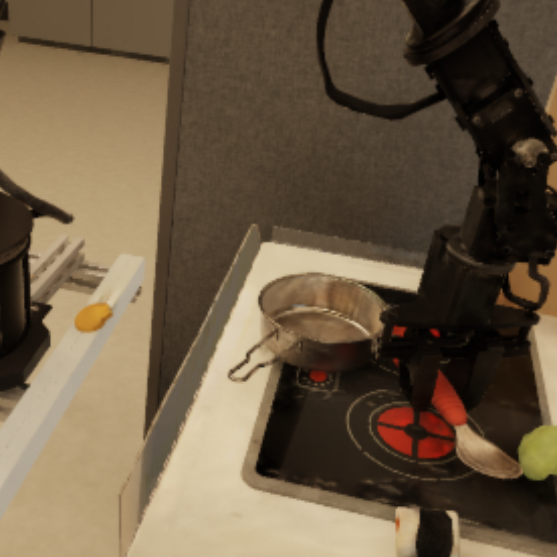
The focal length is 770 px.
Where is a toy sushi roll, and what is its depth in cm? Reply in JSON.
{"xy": [440, 533], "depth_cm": 39.1}
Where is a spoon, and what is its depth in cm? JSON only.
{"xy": [495, 461], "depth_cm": 45.3}
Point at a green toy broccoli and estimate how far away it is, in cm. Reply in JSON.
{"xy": [539, 461], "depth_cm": 46.0}
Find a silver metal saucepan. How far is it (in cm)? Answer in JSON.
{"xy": [319, 323], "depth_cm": 60.4}
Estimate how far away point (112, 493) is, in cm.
138.1
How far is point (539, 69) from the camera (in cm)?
73.3
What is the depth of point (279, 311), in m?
0.611
